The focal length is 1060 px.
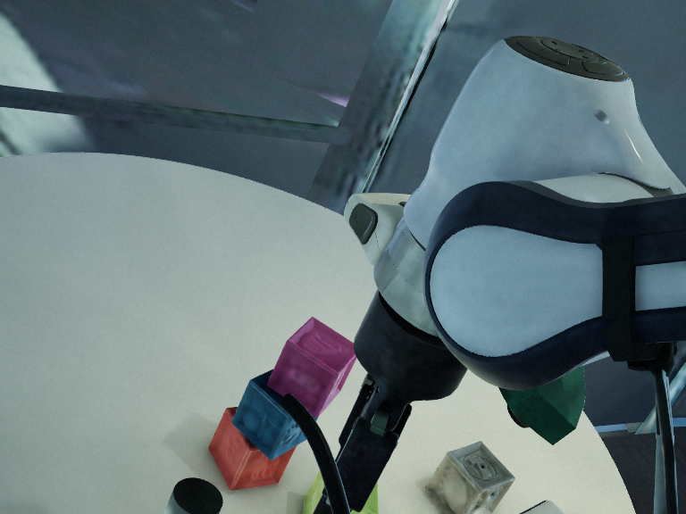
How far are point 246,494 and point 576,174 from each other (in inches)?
21.26

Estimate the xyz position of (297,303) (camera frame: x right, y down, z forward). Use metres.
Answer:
(-0.054, 0.057, 1.276)

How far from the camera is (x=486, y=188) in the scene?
1.641ft

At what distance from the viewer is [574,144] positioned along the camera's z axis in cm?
56.5

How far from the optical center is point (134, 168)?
4.543 ft

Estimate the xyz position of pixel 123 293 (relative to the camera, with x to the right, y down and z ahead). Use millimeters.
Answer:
(-241, 40, 1162)

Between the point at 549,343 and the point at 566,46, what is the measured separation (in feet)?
0.65

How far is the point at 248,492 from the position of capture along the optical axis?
99.1 cm

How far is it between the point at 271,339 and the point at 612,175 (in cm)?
69.2

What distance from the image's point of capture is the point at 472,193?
1.657 feet

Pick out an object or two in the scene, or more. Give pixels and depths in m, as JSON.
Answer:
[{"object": "magenta cube", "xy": [314, 377], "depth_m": 0.926}, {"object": "grey cube", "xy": [488, 484], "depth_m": 1.051}]

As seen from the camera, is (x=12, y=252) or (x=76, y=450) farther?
(x=12, y=252)

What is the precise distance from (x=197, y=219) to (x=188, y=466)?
1.420 feet

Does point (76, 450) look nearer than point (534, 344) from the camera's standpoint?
No

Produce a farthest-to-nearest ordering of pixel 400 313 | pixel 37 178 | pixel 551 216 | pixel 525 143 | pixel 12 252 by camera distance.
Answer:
pixel 37 178
pixel 12 252
pixel 400 313
pixel 525 143
pixel 551 216

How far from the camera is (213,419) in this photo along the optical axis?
1.05 metres

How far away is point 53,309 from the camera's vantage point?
109.5cm

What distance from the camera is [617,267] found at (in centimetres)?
44.9
